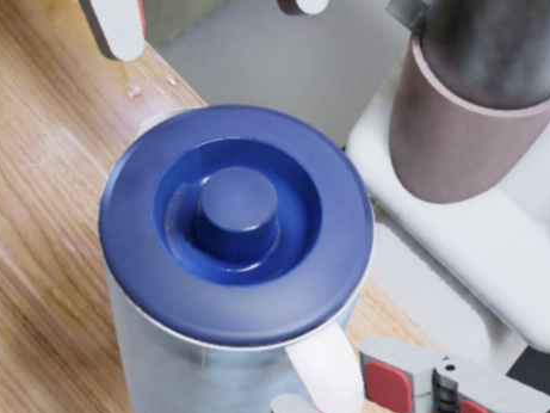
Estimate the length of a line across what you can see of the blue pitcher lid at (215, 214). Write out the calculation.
True size ≈ 15.8 cm
Edge pixels: (115, 164), (356, 285)
Apparent size = √((356 − 115)² + (285 − 164)²) = 270 px
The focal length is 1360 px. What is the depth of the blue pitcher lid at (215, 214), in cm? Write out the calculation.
Depth = focal length × true size / apparent size = 1360 × 15.8 / 270 = 79.6 cm
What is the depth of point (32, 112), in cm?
113.4
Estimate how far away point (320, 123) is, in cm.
218.9
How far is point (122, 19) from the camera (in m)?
0.72
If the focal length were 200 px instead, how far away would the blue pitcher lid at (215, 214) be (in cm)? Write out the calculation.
Depth = focal length × true size / apparent size = 200 × 15.8 / 270 = 11.7 cm
